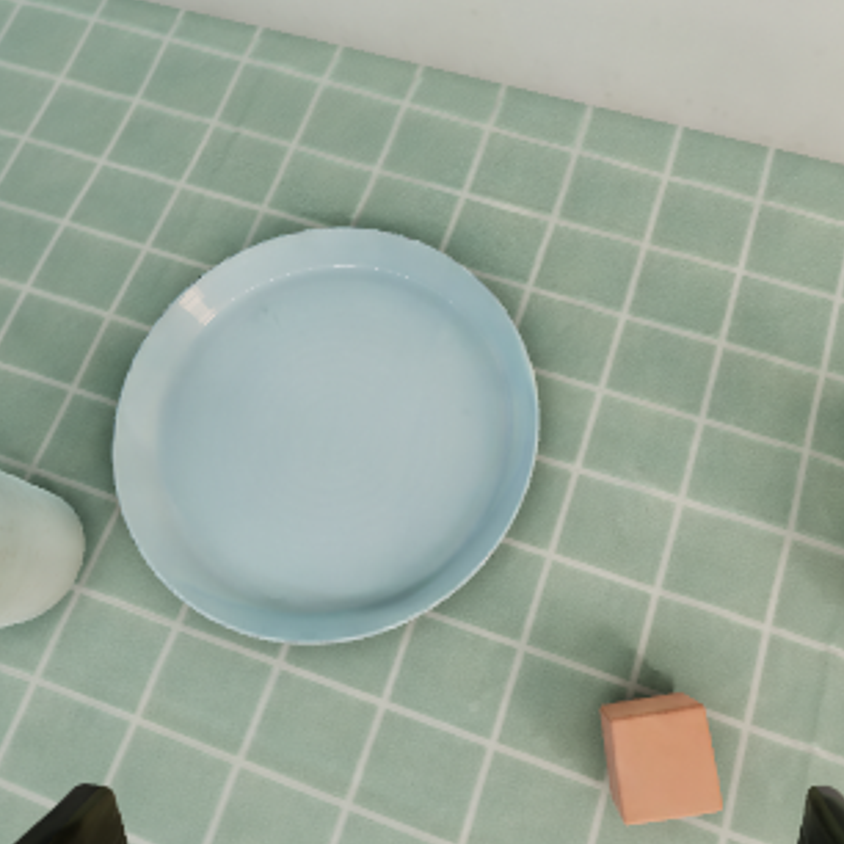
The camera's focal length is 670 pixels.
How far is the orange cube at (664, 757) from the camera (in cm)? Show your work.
Actual span: about 3.9 cm
Opposite edges: (606, 766), (711, 750)
Span in pixels = sqrt((711 - 606)^2 + (766 - 750)^2) = 106 px
Distance from the camera = focal length * actual span / span in pixels = 670 * 3.9 / 106 = 24.7 cm
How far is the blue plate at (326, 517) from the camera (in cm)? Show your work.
Actual span: about 18.2 cm
Opposite edges: (113, 435), (537, 435)
Span in pixels = 537 - 113 = 424 px
Distance from the camera = focal length * actual span / span in pixels = 670 * 18.2 / 424 = 28.8 cm
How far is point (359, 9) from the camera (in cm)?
33.6
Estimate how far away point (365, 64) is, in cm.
36.1
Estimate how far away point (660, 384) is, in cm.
30.8
